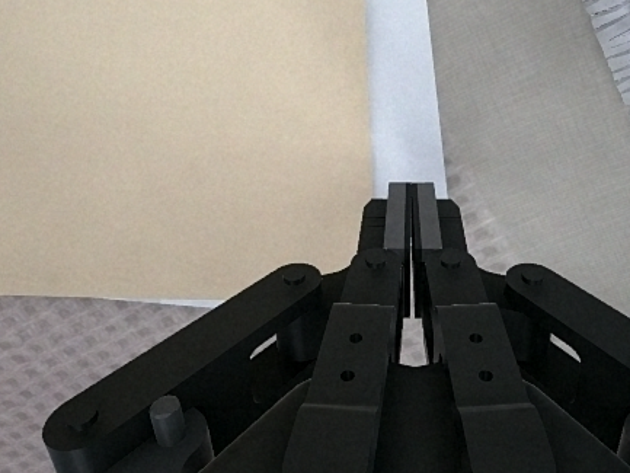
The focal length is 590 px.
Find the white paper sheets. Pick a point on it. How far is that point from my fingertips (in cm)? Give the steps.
Where the fingertips would meet: pixel (411, 221), depth ≈ 17.6 cm
White paper sheets: pixel (395, 154), depth ≈ 19.9 cm
Ahead = object depth − fingertip depth = 19.9 − 17.6 = 2.3 cm
Right of the fingertips ≈ -0.5 cm
Down from the fingertips ≈ -2.0 cm
Distance = √(ahead² + right² + down²) = √(2.3² + (-0.5)² + (-2.0)²) = 3.1 cm
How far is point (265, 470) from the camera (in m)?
0.091
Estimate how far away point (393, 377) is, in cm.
10.8
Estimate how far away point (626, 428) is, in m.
0.106
